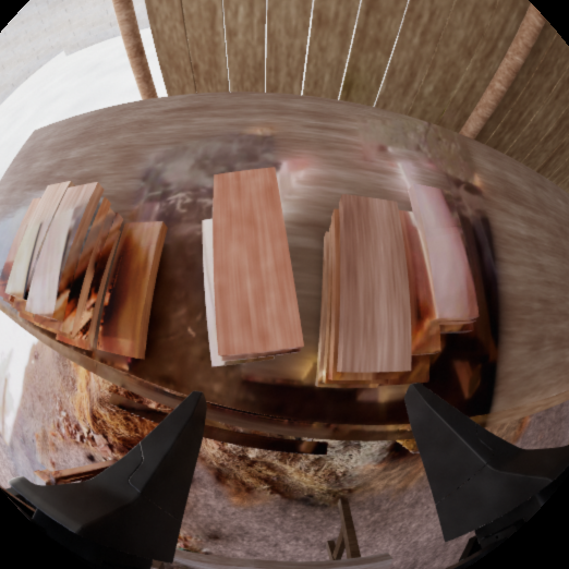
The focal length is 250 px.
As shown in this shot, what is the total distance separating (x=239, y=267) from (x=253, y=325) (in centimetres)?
5.5

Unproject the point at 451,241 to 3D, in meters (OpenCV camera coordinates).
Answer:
(0.228, -0.053, 0.281)

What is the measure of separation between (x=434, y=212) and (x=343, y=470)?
0.872 m

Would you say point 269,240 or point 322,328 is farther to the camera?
point 322,328

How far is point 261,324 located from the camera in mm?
208

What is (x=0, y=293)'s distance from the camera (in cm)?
22.1

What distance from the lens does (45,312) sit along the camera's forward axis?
20.1 centimetres

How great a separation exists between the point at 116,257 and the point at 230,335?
0.243 meters

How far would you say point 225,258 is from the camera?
0.226 metres

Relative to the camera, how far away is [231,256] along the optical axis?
22.7 cm

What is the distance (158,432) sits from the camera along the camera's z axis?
0.211 ft

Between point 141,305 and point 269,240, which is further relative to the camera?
point 141,305

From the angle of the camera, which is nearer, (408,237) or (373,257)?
(373,257)

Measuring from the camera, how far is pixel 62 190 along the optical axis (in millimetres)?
260

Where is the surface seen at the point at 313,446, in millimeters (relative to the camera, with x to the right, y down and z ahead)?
(36, 199, 260)

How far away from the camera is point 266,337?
0.204 meters

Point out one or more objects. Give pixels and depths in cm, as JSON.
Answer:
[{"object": "reddish plank", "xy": [241, 209], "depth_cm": 24.4}, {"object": "orange-brown plank", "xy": [124, 282], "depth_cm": 29.8}]

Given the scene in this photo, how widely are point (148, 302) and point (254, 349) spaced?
189mm
